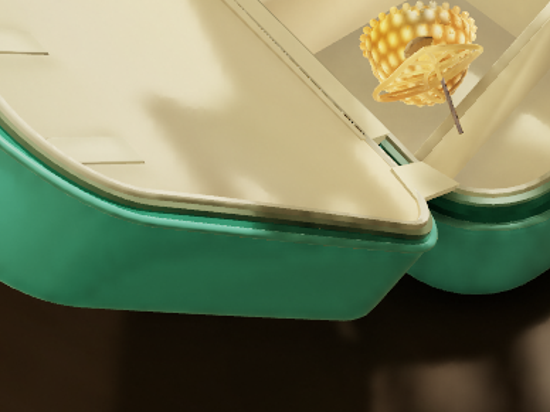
- In this picture, how far from the camera is the spot at pixel (167,353)? Measure in inches. Number only.
= 14.2
- The spot at pixel (67,238) and the spot at pixel (167,353): distance? Measure in inches. Number only.
= 3.6
- From the camera, how far is the spot at pixel (462,385)? Measure in inches. Number only.
= 14.1
- what depth is the spot at pixel (491,88) at
Measure in inches. Number only.
= 14.4
- If you stretched a string from the spot at pixel (179,67) straight to the spot at pixel (491,88), how long would it be? Measure in inches. Number only.
= 2.3
- From the camera, how far is the spot at pixel (533,116)? Measure in inches. Number only.
= 15.2
